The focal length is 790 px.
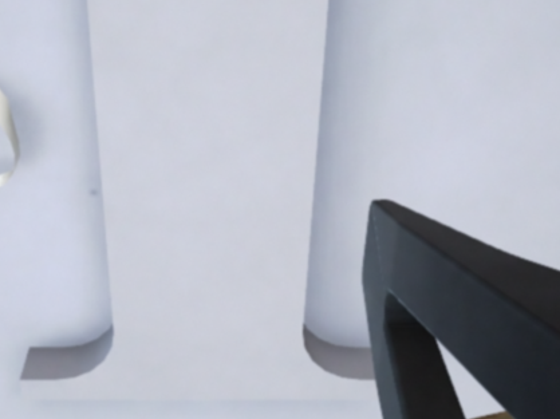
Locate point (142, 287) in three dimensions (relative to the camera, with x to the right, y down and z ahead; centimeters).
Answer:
(-3.7, 2.1, 21.3)

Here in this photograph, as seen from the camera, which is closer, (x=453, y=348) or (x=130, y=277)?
(x=453, y=348)

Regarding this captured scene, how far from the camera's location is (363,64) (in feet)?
0.652

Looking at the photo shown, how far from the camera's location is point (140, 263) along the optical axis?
208 mm

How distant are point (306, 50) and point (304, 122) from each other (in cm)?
1.8

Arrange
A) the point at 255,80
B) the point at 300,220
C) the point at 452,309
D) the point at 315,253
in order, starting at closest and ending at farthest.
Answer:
1. the point at 452,309
2. the point at 255,80
3. the point at 300,220
4. the point at 315,253

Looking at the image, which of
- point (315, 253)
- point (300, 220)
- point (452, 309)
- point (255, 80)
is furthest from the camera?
point (315, 253)

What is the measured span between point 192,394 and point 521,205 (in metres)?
0.108

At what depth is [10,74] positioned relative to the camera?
0.192m

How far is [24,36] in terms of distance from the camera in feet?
0.615

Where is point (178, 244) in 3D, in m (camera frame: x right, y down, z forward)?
(-0.026, 0.009, 0.206)

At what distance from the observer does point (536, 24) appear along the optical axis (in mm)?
197

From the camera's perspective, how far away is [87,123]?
0.201 meters

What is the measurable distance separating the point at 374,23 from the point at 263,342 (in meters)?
0.093

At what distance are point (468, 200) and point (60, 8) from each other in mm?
119

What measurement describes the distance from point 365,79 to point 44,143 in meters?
0.084

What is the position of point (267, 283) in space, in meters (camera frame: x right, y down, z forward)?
(-0.004, 0.020, 0.215)

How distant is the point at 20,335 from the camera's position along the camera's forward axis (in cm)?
23.7

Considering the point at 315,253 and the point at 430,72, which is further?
the point at 315,253

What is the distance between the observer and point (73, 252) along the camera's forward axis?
0.222 meters

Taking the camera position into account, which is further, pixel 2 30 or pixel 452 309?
pixel 2 30

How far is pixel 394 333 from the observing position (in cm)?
10.5
